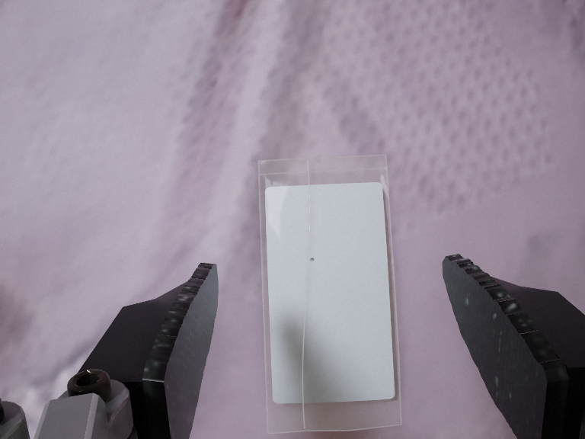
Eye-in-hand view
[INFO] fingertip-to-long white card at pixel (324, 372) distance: 1.9 inches
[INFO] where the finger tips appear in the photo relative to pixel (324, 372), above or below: above
